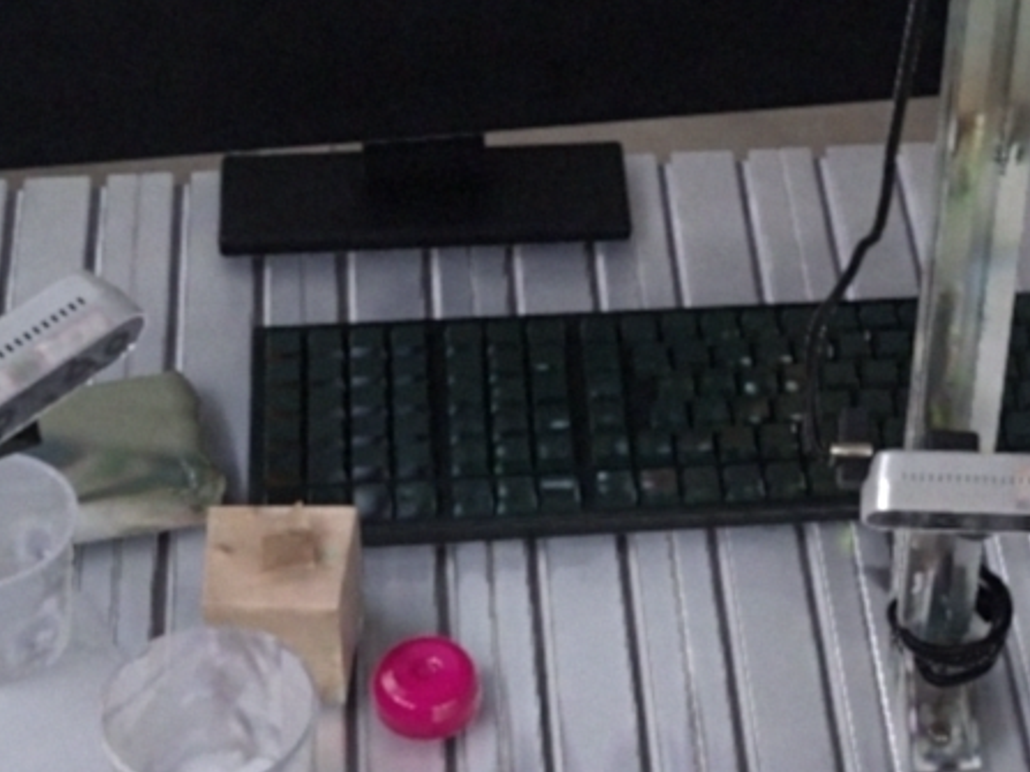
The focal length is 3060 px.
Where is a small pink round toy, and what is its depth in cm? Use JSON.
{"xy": [415, 697], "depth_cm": 125.7}
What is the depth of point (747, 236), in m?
1.53
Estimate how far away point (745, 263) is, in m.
1.51
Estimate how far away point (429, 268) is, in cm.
149.6
